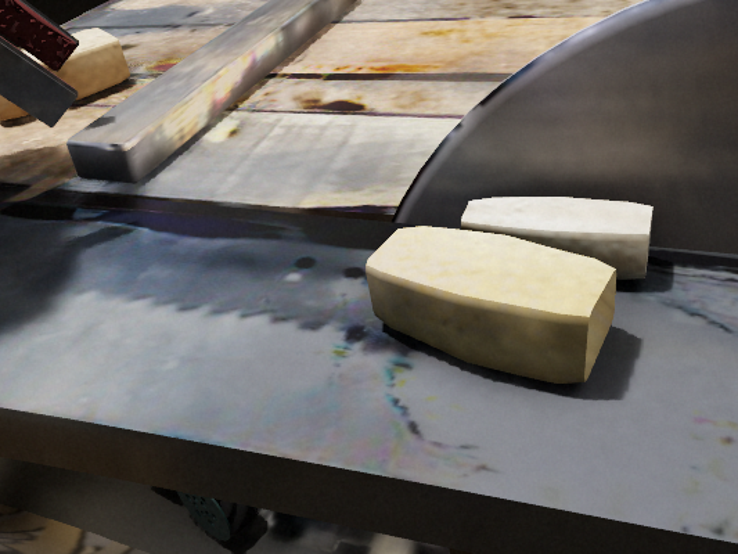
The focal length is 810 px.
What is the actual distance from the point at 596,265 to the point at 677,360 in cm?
3.8

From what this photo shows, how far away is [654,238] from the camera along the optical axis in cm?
29.2

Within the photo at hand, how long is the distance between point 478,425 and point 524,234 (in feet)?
0.24

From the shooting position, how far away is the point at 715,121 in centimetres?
26.3

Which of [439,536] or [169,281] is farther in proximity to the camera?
[169,281]

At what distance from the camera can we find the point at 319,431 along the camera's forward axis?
9.36 inches

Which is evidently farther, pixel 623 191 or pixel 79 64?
pixel 79 64

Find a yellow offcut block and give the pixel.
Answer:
(517, 326)

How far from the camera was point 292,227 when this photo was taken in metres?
0.33

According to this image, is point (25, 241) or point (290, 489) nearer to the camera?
point (290, 489)

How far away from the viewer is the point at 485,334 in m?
0.24

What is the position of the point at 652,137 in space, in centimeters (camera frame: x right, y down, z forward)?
(9.4, -4.6, 27.3)

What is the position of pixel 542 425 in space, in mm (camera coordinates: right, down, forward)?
(49, 42, 230)

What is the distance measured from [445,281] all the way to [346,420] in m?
0.05

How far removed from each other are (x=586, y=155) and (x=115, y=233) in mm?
197

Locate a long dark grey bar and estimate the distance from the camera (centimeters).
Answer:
(202, 82), 42.6 centimeters

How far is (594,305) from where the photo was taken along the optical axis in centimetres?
22.7

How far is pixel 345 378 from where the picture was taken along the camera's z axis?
255 millimetres

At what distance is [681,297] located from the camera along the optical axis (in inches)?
10.57
